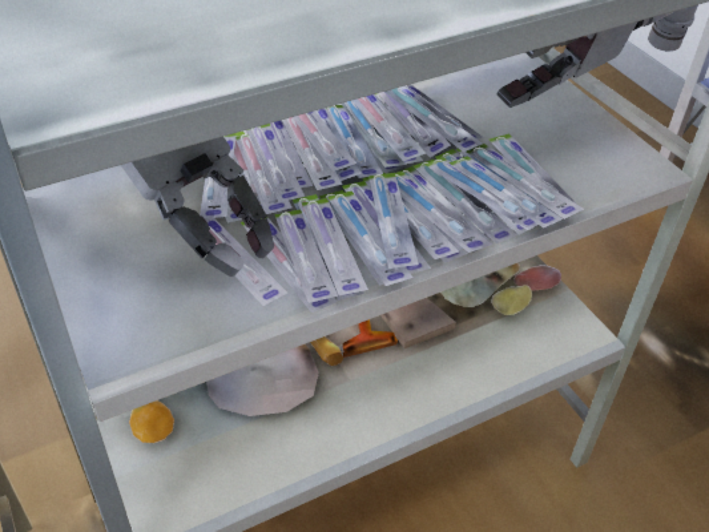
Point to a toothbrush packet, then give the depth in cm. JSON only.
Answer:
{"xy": [419, 132], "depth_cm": 156.0}

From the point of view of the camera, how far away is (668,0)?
3.840 ft

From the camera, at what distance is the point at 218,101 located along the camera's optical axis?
92.1cm

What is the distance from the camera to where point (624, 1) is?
112.9 cm

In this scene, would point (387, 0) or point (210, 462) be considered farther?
point (210, 462)

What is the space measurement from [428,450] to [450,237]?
39.70 inches

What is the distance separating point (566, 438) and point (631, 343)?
1.684 feet

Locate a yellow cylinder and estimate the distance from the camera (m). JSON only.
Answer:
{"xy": [323, 347], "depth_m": 1.791}

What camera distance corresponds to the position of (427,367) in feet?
5.877

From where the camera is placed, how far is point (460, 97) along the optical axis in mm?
1680

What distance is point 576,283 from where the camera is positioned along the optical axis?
2.694 metres

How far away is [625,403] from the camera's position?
2365 mm

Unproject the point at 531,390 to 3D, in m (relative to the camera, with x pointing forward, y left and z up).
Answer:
(1.761, -0.371, -0.261)

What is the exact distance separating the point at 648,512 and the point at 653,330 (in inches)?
24.93

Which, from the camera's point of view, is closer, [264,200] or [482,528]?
[264,200]

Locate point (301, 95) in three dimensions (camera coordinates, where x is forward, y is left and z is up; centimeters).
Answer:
(96.7, 6.1, 19.7)

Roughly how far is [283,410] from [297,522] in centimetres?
52.1

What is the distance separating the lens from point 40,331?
100.2 cm

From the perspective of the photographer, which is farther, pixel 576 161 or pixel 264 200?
pixel 576 161
